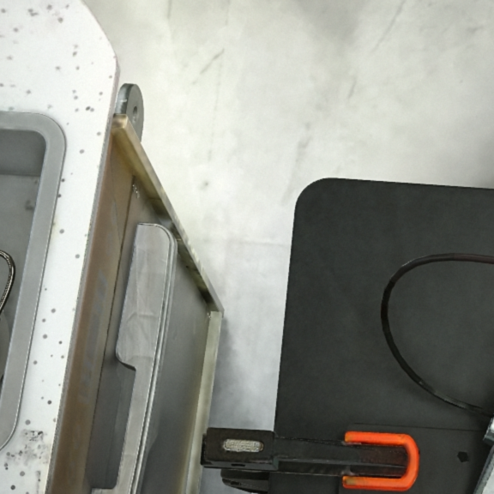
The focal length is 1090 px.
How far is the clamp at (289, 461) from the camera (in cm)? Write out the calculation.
Physical span ~ 10.9 cm
Edges: (200, 459), (418, 466)
Span in the image = sqrt((418 - 200)**2 + (466 - 459)**2) = 218 px
Depth = focal length * physical span / span in the image = 1090 * 10.9 / 218 = 54.5 cm
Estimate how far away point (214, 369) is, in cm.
129.4
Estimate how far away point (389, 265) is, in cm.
60.7
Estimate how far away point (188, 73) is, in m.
1.448
